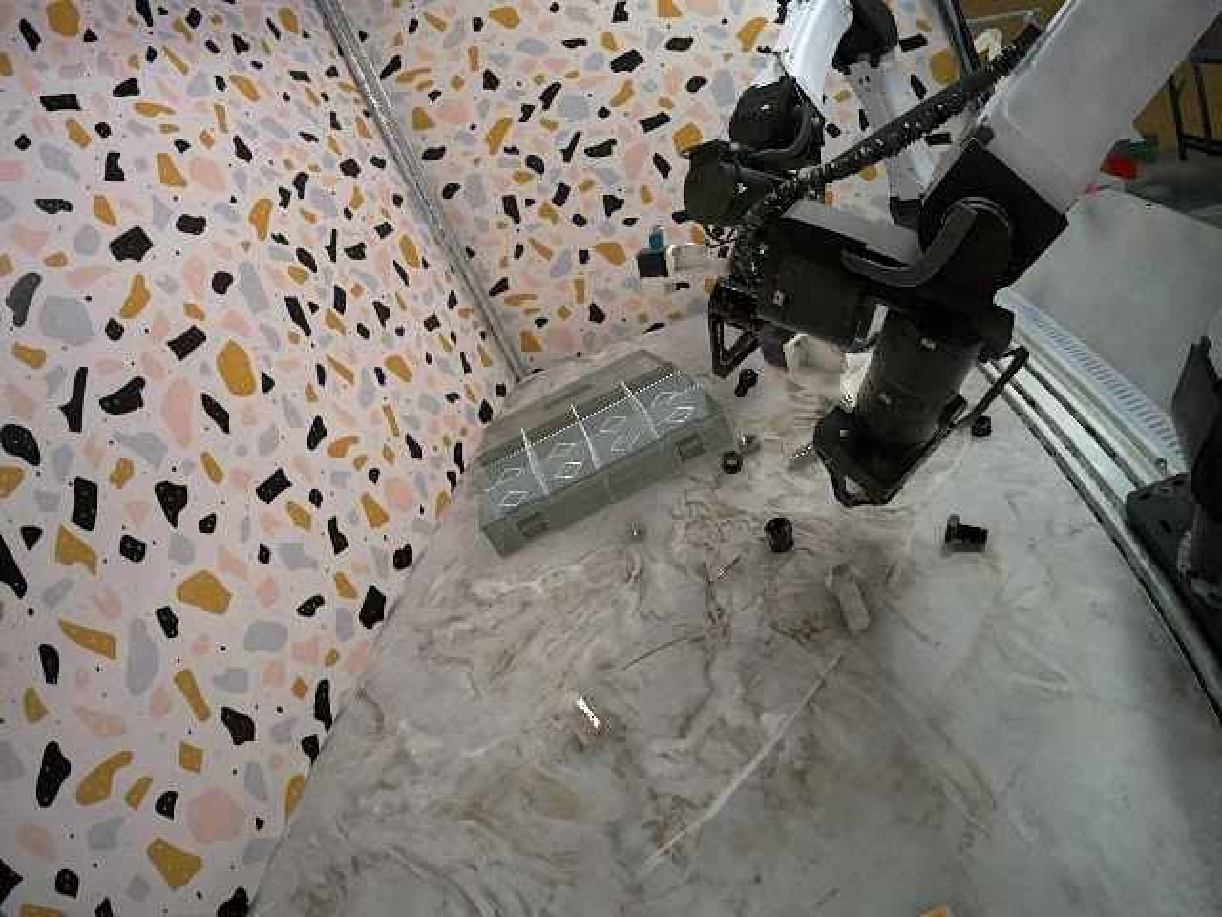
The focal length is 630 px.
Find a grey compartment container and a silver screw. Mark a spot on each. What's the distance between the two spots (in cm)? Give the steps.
Grey compartment container: pixel (524, 463), depth ≈ 77.4 cm
Silver screw: pixel (852, 606), depth ≈ 41.2 cm
Gap in the image plane ≈ 29.5 cm
Depth gap = 77.4 − 41.2 = 36.2 cm
Total distance = √(gap in the image plane² + depth gap²) = √(29.5² + 36.2²) = 46.7 cm
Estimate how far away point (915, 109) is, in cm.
23.3
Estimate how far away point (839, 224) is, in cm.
29.7
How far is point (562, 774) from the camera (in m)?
0.41
